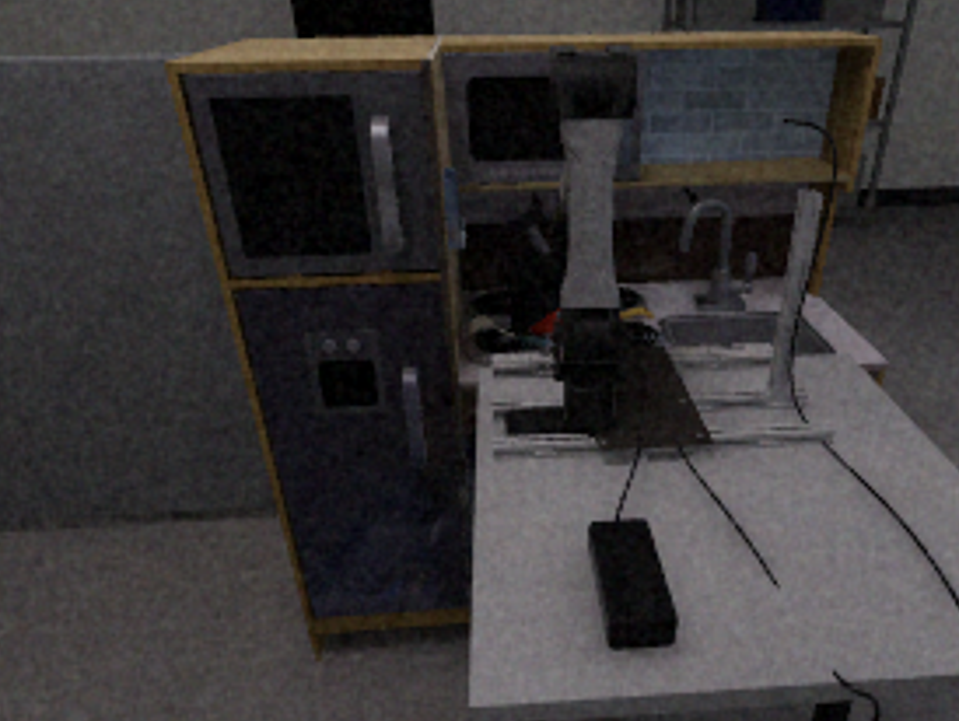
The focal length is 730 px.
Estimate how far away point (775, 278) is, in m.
1.490
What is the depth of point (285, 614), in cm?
151.6
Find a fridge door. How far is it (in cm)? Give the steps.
Location: (344, 344)
Opposite edges: (277, 456), (454, 440)
Span in the image = √((454 - 277)² + (456 - 440)²) = 178 px
Actual span ≈ 28.5 cm
Depth = focal length · actual span / span in the image = 730 · 28.5 / 178 = 116.9 cm
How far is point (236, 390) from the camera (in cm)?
160.3
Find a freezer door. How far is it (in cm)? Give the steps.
Location: (313, 176)
Opposite edges: (206, 175), (429, 167)
Span in the image = √((429 - 206)² + (175 - 167)²) = 223 px
Actual span ≈ 28.7 cm
Depth = focal length · actual span / span in the image = 730 · 28.7 / 223 = 94.0 cm
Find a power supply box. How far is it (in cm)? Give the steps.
Location: (652, 610)
Opposite edges: (595, 591), (664, 578)
Span in the image = √((664 - 595)² + (591 - 578)²) = 70 px
Actual span ≈ 6.1 cm
Depth = focal length · actual span / span in the image = 730 · 6.1 / 70 = 63.6 cm
